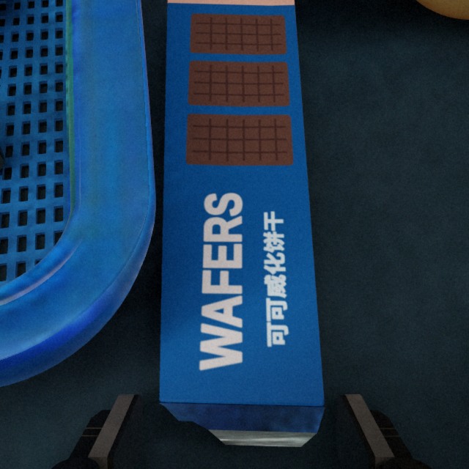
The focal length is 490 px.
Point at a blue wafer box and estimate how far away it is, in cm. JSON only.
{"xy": [232, 96], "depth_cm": 17.9}
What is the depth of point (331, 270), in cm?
20.3
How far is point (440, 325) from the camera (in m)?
0.193
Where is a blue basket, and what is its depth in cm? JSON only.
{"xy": [99, 124], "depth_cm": 10.8}
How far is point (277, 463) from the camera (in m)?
0.172
